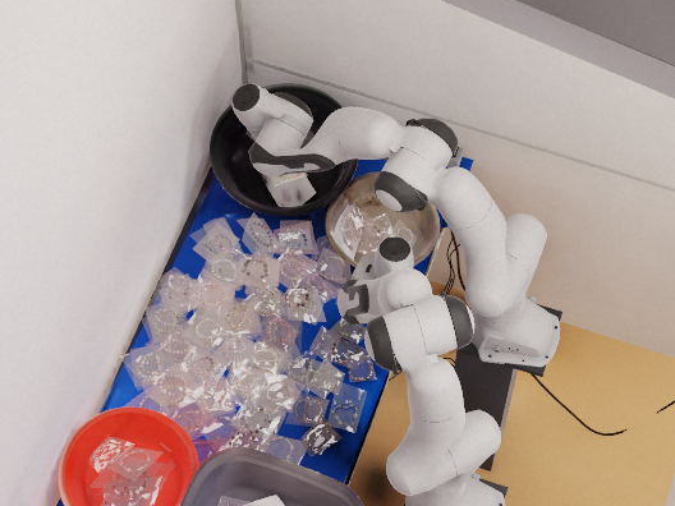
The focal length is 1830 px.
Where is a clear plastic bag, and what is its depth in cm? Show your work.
Position in the image: (114, 450)
Opposite edges: (91, 465), (123, 439)
Apparent size = √((123 − 91)² + (465 − 439)²) = 41 px
True size ≈ 9.3 cm
Distance from the camera = focal length × true size ÷ apparent size = 1830 × 9.3 ÷ 41 = 415.1 cm
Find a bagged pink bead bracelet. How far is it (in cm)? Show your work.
Position in the image: (270, 331)
Opposite edges: (261, 322), (296, 336)
Apparent size = √((296 − 261)² + (336 − 322)²) = 38 px
True size ≈ 8.9 cm
Distance from the camera = focal length × true size ÷ apparent size = 1830 × 8.9 ÷ 38 = 428.6 cm
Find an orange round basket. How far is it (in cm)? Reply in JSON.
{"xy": [79, 469], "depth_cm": 411.2}
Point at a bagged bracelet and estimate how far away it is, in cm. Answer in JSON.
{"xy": [146, 359], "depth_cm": 422.7}
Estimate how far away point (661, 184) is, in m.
4.353
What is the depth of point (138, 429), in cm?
415.4
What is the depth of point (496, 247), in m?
3.914
